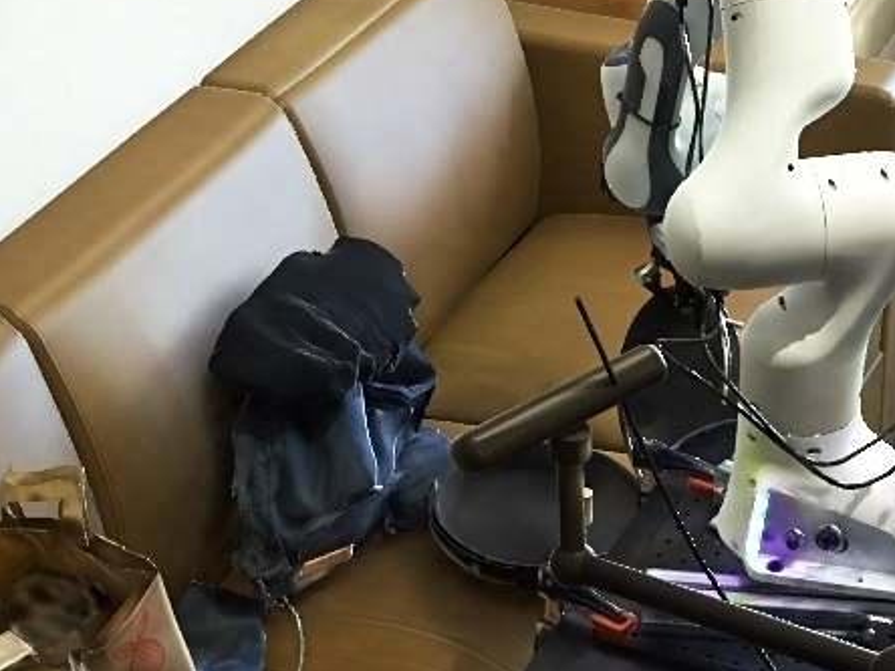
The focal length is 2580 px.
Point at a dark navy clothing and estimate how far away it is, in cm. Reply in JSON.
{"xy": [329, 303], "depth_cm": 299.5}
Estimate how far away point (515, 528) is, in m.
3.005
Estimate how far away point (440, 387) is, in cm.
339.3
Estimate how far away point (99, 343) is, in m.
2.863
